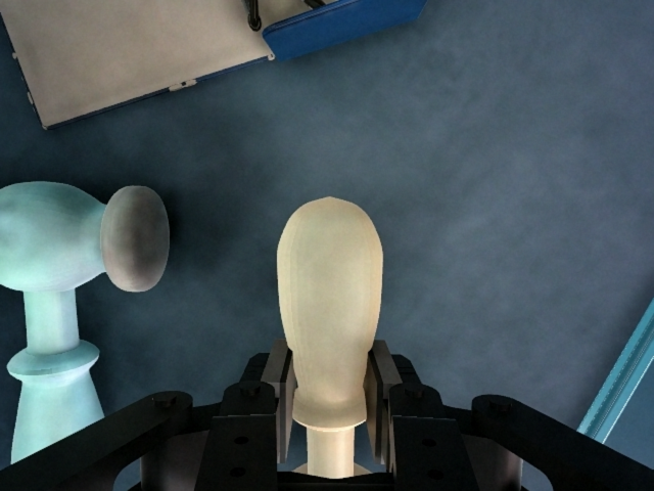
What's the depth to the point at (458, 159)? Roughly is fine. 7 inches
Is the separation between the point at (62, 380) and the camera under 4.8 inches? Nope
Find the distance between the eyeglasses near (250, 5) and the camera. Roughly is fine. 6 inches
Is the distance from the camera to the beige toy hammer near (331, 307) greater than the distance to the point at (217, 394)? Nope
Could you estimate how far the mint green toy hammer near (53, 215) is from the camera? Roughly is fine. 6 inches
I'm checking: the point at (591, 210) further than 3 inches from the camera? Yep
